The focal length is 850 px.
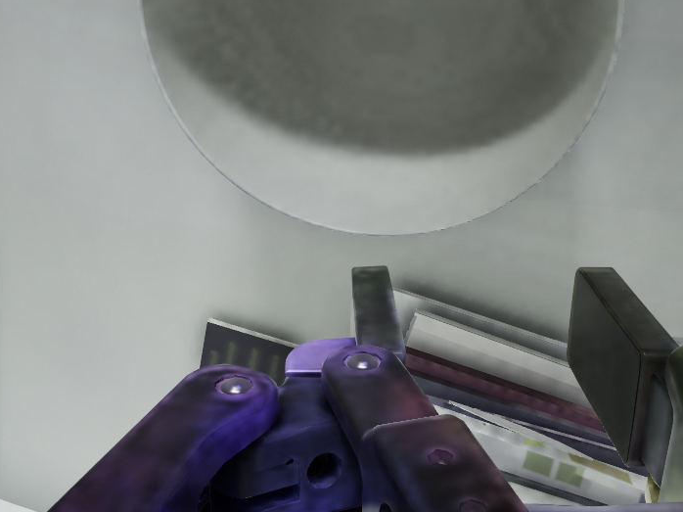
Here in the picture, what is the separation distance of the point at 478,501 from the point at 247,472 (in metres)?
0.039

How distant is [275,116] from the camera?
374 mm

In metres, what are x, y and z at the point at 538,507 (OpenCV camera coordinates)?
(0.023, 0.029, 0.098)

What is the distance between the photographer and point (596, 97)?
11.64 inches

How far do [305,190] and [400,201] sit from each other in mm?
40

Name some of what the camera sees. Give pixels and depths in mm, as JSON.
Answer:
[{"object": "thin magazine", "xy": [564, 441], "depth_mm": 412}, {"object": "maroon magazine", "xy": [478, 379], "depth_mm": 414}]

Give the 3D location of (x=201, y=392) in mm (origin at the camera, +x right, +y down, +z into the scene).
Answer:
(-19, 18, 115)

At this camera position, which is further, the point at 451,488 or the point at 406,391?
the point at 406,391

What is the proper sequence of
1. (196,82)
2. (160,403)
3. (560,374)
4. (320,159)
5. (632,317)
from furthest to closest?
1. (560,374)
2. (320,159)
3. (196,82)
4. (632,317)
5. (160,403)

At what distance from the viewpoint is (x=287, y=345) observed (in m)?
0.456

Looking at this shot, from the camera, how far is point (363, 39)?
0.367m

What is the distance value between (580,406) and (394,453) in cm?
34.1

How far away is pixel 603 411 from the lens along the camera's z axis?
152mm

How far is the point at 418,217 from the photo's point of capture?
1.129 feet

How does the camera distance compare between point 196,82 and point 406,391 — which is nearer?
point 406,391

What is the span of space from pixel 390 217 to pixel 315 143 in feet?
0.179

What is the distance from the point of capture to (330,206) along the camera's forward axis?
35.4cm

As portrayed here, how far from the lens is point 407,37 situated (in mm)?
363
